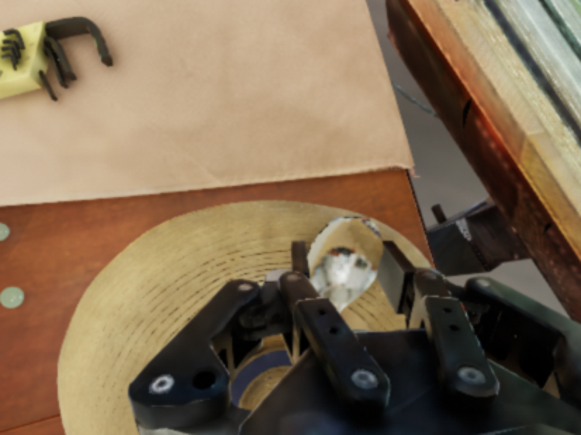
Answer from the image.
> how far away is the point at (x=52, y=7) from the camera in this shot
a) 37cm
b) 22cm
a)
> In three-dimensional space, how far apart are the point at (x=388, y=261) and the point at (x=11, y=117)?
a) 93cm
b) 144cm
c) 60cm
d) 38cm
d)
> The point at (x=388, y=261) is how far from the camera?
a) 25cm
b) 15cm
b)
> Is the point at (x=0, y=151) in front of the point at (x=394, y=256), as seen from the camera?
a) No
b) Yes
a)
